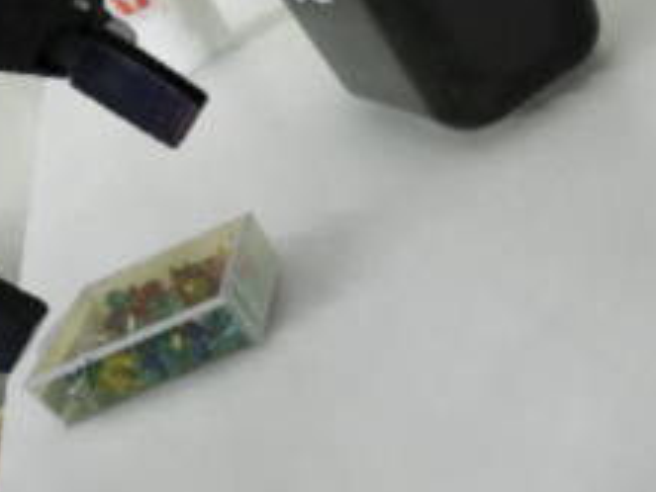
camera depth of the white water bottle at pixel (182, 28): 80.6 cm
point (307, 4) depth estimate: 39.1 cm
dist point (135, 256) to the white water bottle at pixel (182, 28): 43.1 cm
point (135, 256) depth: 45.0 cm
